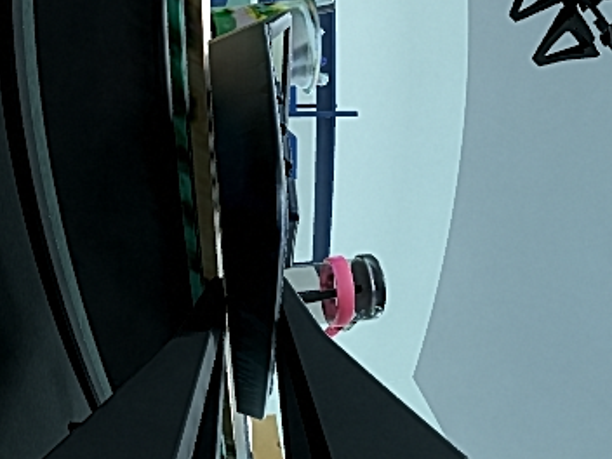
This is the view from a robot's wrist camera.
With respect to the fingers, the surface at column 79, row 18 is located on the left.
Taken left-right from the claw, the surface at column 101, row 249 is located 5.0 centimetres to the left.
The depth at the surface at column 101, row 249 is 12.4 centimetres.
Moving straight along its axis, the tool tip reaches the level of the surface at column 266, row 44 after 5.3 centimetres.
Along the tool axis, the surface at column 79, row 18 sits beyond the tool tip by 3.2 centimetres.
